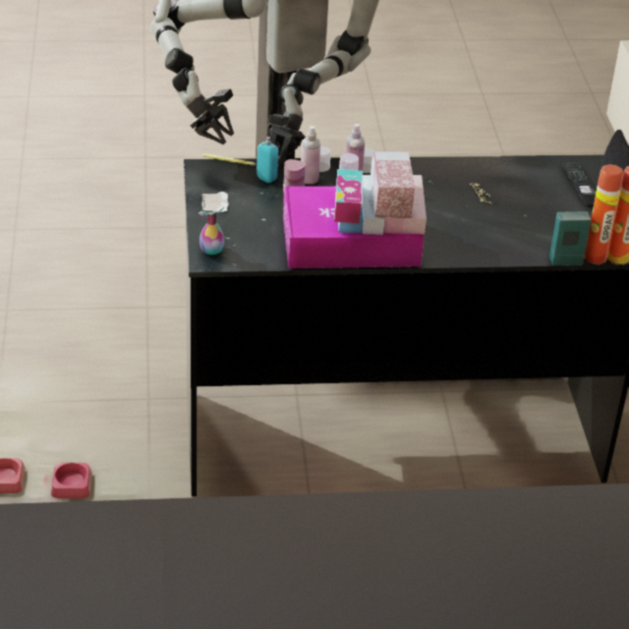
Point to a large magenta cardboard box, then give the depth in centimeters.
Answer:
(314, 224), 395.9 centimeters

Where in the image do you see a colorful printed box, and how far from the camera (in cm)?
(349, 178), 394.6 cm

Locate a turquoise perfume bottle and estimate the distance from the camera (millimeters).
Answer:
[267, 150], 4220 millimeters

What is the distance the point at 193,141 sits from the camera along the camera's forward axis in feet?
19.53

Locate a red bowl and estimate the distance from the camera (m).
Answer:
(80, 480), 4.472 m

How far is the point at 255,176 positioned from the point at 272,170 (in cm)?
7.6

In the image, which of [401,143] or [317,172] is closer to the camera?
[317,172]

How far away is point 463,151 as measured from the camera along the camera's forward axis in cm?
598.4

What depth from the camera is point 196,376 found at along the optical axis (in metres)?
4.17

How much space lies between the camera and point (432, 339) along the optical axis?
164.53 inches

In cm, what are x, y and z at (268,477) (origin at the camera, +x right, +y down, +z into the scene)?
(-13.4, 47.7, 452.5)

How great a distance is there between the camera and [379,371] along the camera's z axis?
166.68 inches

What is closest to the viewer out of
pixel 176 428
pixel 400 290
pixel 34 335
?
pixel 400 290

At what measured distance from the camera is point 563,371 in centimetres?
429.6

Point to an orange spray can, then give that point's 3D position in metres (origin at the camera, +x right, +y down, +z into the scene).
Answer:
(605, 203), at (0.743, -0.282, 3.935)

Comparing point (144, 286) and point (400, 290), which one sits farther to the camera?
point (144, 286)

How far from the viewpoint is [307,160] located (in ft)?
13.91

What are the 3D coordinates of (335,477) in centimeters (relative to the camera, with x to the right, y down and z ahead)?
(6.2, 47.8, 453.8)

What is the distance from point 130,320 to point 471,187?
1.34 meters

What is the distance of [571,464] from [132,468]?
4.296 ft

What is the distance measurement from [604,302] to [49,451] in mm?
1677

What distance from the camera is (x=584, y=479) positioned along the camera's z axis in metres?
4.58
